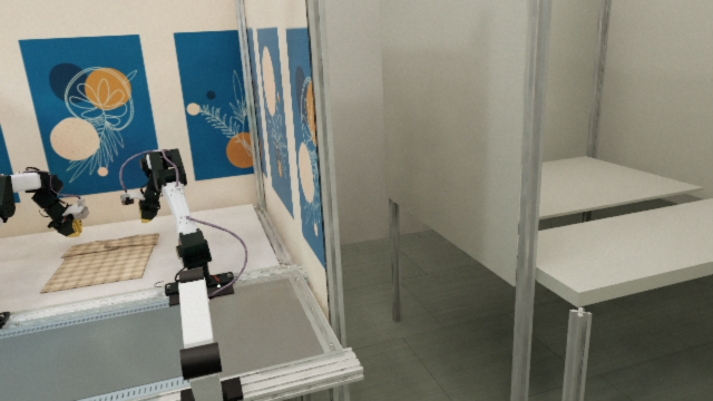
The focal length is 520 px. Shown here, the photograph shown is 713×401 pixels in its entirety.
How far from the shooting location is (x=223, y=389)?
0.925 m

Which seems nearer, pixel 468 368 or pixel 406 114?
pixel 406 114

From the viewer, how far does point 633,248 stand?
5.451 feet

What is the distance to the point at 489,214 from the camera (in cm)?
167.6

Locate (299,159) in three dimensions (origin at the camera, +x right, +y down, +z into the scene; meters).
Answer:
(-0.167, -0.118, 1.501)

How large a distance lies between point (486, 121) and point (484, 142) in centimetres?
6.6

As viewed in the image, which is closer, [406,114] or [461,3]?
[461,3]

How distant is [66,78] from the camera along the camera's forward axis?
1985 millimetres

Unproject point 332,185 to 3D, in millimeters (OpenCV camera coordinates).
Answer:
(-61, -38, 1318)

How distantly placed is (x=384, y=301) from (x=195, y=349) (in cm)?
224.7

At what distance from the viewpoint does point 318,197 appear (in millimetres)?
1336

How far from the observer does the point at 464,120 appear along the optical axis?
174.6 centimetres

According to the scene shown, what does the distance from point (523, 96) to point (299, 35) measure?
63.1 cm

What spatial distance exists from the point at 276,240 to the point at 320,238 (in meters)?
0.664

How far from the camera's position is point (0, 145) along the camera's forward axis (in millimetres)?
1975

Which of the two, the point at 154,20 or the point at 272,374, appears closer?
the point at 272,374

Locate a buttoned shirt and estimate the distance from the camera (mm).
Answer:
(130, 260), 1761 mm

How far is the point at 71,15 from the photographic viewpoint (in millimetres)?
1935
